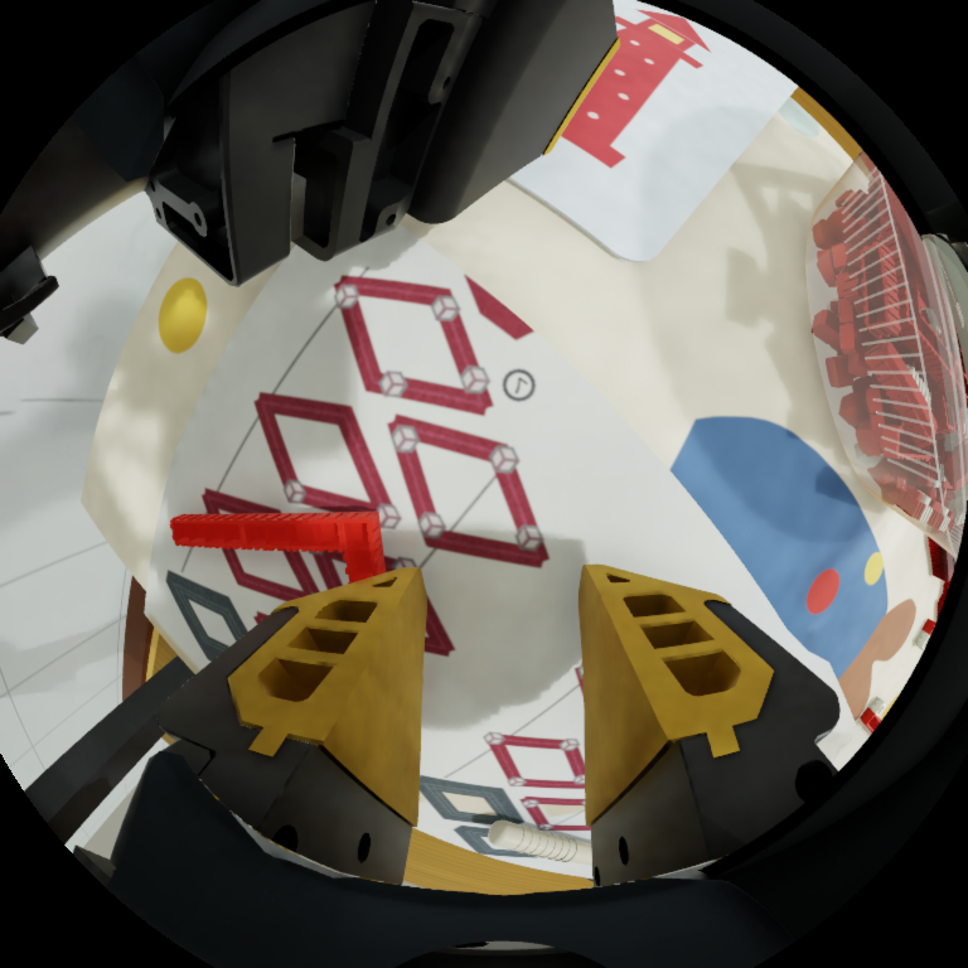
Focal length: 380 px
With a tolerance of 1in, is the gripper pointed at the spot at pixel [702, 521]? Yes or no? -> No.
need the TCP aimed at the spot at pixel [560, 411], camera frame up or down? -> up
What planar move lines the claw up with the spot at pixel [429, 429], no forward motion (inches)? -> left: 0.7; up: 1.3
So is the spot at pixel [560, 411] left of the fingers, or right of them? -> right
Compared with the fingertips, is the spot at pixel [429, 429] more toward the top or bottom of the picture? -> Top.
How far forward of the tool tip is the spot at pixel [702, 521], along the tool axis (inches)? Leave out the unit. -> 0.4
